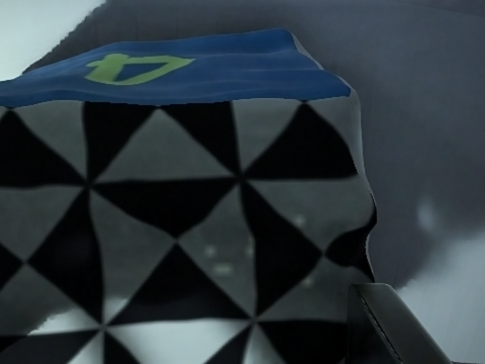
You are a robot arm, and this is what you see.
**Question:** Looking down the gripper's axis, how far ahead of the tips is pixel (405, 297)?
**Answer:** About 81 mm.

**Question:** What left/right and up/down correction puts pixel (431, 203) dead ahead of the jaws?
**Answer:** Right 76 mm, up 4 mm.

**Question:** Could you work out how far sideways the hand needs to shift to line up with pixel (270, 43)?
**Answer:** Right 28 mm.

**Question:** How far forward, along the gripper's axis, is pixel (431, 203) from the tips of the jaws?
**Answer:** About 81 mm.

